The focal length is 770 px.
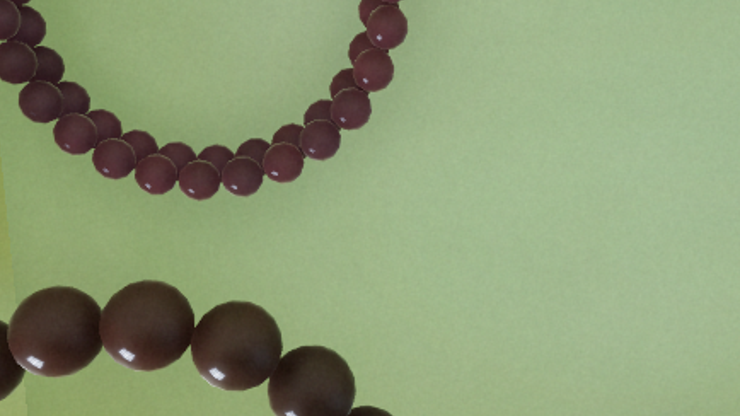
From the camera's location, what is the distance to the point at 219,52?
0.384 ft

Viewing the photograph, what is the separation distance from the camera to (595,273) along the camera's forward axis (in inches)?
4.89

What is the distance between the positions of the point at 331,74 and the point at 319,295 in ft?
0.12

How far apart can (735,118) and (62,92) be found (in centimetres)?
10.0

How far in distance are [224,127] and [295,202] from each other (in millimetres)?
16

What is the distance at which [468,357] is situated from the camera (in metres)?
0.13

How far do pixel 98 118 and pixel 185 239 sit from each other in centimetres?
2.4

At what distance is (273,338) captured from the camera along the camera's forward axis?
7.6 centimetres

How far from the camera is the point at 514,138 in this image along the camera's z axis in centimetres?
11.9

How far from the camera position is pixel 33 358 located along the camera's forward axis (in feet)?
0.24

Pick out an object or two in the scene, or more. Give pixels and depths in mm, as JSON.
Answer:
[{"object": "dark maroon bead bracelet", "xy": [9, 14], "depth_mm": 105}, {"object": "dark brown bead bracelet", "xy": [132, 324], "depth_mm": 73}]

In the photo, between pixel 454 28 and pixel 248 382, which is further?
pixel 454 28

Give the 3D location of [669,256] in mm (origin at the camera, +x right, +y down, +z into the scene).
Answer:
(48, 8, 123)

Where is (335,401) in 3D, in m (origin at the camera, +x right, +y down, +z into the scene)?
(-0.003, 0.019, 0.076)

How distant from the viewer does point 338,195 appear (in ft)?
0.40

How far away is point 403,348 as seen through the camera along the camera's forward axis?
128 mm

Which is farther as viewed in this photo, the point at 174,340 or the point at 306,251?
the point at 306,251
